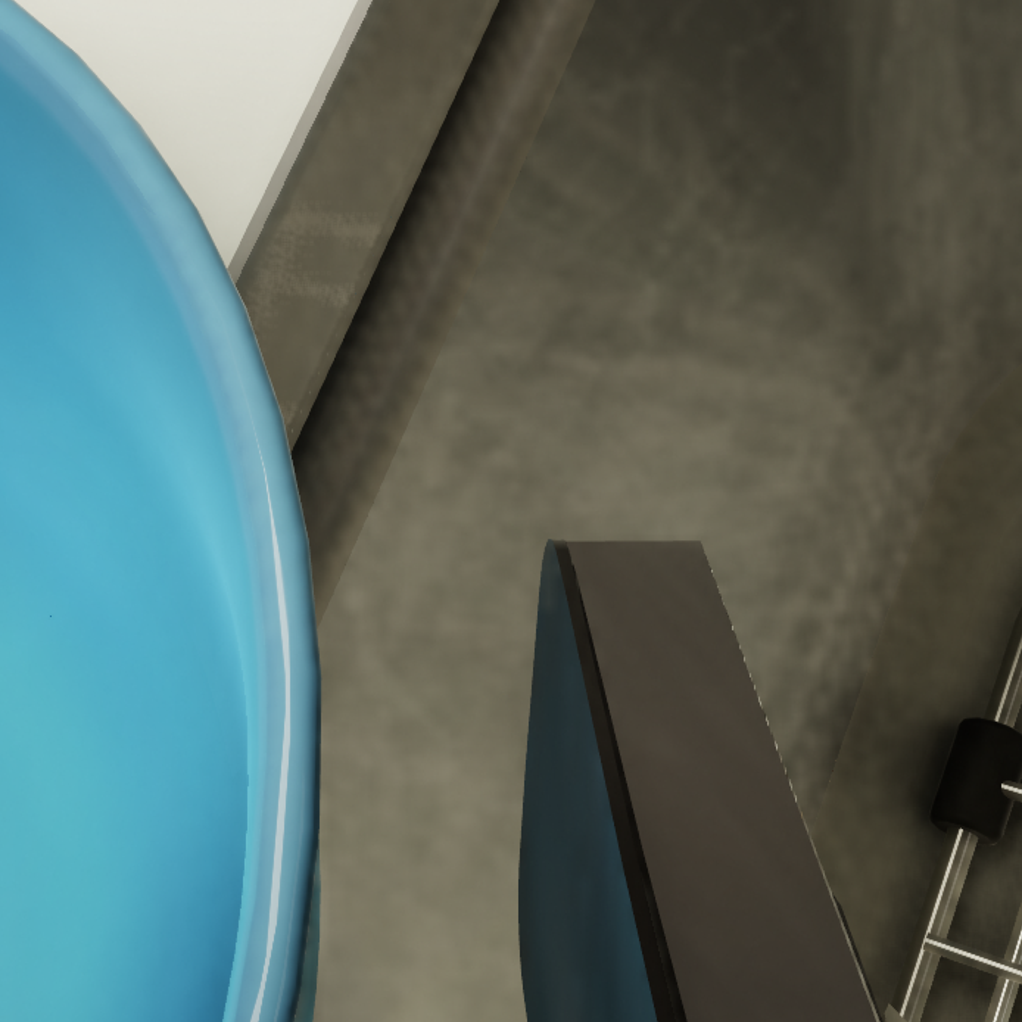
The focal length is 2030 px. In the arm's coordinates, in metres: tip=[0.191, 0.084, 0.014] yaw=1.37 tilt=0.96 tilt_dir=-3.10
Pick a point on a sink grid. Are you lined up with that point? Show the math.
Sink grid: at (966, 798)
Going straight down, the gripper lands at: (255, 801)
Error right in the picture ≈ 0.033 m
Error up in the picture ≈ 0.066 m
Picture right, in the arm's axes = (cos(yaw), sin(yaw)) = (cos(1.37), sin(1.37)) = (0.199, 0.980)
Picture up, in the arm's axes = (-sin(yaw), cos(yaw)) = (-0.980, 0.199)
Move = error right * picture right + error up * picture up = 0.033 * (0.199, 0.980) + 0.066 * (-0.980, 0.199) = (-0.058, 0.045) m
Target = tip + move = (0.191, 0.084) + (-0.058, 0.045) = (0.133, 0.129) m
Distance to move = sqrt((-0.058)^2 + 0.045^2) = 0.073 m
Lined up (within 0.02 m)? 0.073 >= 0.02, so no
